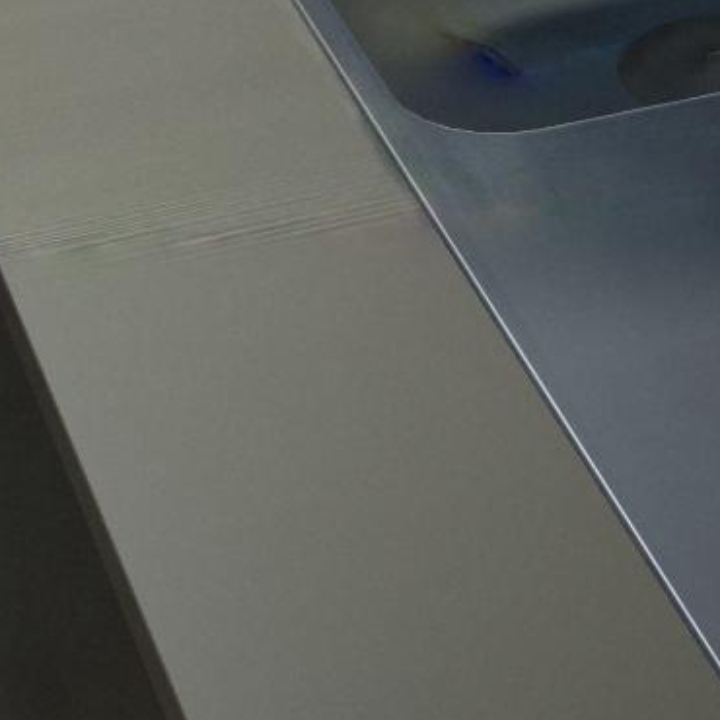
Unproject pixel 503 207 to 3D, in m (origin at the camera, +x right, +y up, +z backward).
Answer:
(0.040, 0.042, -0.855)

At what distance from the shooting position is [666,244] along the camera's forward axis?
0.84 metres

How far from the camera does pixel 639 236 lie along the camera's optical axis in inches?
33.09

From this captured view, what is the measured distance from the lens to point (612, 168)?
2.850ft

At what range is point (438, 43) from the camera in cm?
120.7

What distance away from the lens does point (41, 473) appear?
1.03m

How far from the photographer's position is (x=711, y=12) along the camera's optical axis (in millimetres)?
1218

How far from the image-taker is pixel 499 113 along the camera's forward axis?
45.78 inches

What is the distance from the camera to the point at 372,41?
47.64 inches

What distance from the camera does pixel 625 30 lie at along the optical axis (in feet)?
3.97
